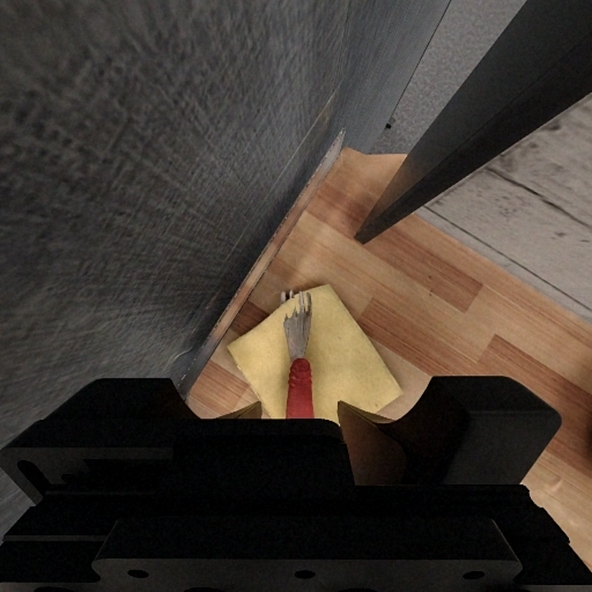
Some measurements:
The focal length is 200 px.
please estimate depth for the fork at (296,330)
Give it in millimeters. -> 167 mm from the camera.
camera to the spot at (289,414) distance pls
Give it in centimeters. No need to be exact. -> 16 cm.
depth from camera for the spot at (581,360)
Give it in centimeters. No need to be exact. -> I'd say 17 cm.
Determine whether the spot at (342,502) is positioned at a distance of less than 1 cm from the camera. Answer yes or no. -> no
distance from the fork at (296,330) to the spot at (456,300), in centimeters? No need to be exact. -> Close to 14 cm.
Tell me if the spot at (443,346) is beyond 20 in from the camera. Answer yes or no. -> no
